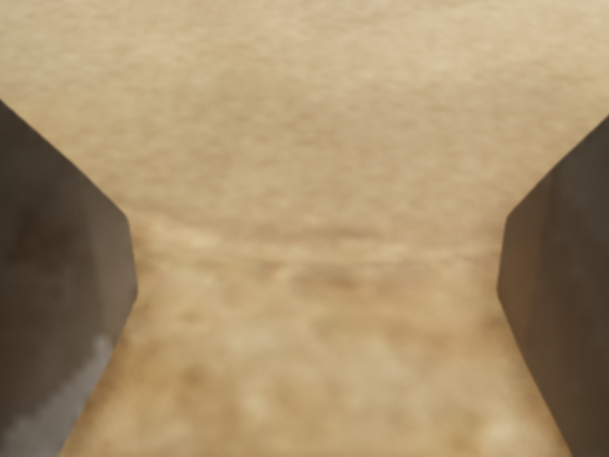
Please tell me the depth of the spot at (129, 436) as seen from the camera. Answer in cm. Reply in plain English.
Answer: From the viewpoint of this photo, the spot at (129, 436) is 8.4 cm away.
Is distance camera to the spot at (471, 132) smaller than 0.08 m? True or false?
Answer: false
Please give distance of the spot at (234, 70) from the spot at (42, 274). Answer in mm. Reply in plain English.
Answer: Measured point to point, the spot at (234, 70) and the spot at (42, 274) are 78 mm apart.
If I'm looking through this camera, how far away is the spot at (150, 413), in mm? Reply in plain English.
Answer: In camera coordinates, the spot at (150, 413) has a depth of 86 mm.
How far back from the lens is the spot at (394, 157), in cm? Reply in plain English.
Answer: From where the picture was taken, the spot at (394, 157) is about 11.6 cm away.
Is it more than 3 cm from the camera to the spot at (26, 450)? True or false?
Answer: true
